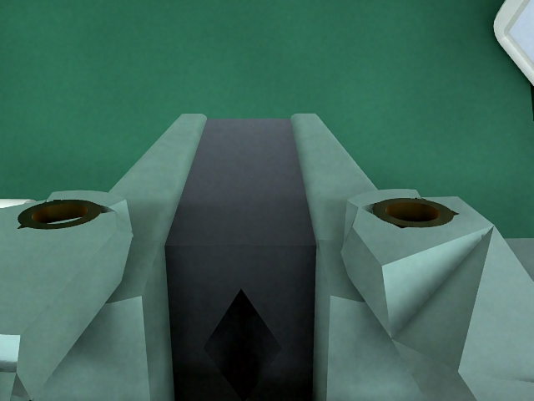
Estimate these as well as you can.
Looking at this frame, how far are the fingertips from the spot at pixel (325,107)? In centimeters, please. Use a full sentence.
The distance from the fingertips to the spot at pixel (325,107) is 15.1 cm.
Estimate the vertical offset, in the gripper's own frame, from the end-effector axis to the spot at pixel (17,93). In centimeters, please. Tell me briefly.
Move the gripper 1.3 cm down.
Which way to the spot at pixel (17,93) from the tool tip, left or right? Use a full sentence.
To center on the spot at pixel (17,93), the arm must translate left.
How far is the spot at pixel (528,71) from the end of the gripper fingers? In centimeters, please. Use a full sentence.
The Euclidean distance from the gripper fingertips to the spot at pixel (528,71) is 18.6 cm.
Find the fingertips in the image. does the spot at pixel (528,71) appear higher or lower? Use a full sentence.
In the image, the spot at pixel (528,71) appears higher than the fingertips.
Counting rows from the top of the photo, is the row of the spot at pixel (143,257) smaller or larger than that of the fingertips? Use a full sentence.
The row number is larger for the spot at pixel (143,257).
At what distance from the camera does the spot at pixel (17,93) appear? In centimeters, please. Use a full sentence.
The camera is separated from the spot at pixel (17,93) by 24.8 cm.
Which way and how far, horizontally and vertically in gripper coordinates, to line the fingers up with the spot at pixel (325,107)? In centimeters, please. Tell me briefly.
Move 2.8 cm right and 1.9 cm down.
